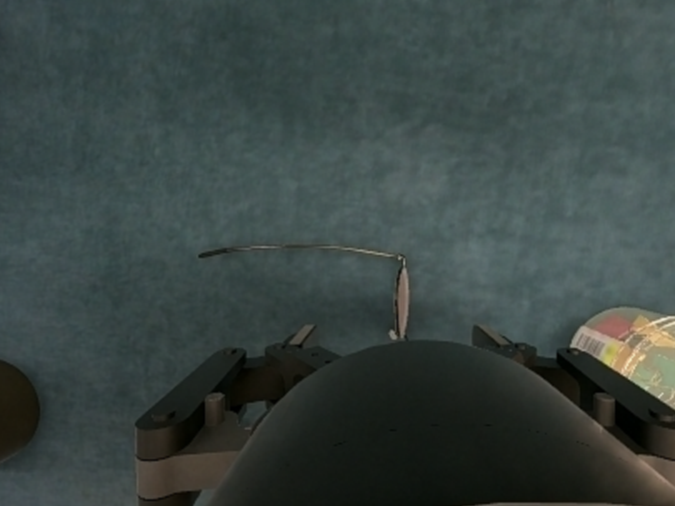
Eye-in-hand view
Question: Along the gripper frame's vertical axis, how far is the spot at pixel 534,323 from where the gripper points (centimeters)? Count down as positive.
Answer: 1.0

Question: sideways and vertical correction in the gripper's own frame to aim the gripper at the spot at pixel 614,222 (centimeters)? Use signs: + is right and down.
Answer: [18.0, -7.3]

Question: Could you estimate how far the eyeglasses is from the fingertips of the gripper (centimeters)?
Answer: 3.9

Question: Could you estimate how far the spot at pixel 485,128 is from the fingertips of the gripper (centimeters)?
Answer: 18.3

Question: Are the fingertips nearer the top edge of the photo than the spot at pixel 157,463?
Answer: yes

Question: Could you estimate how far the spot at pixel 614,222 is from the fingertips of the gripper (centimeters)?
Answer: 20.8

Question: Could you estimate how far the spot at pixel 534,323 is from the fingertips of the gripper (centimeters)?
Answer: 14.1

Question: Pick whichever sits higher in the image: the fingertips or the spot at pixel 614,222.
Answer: the spot at pixel 614,222

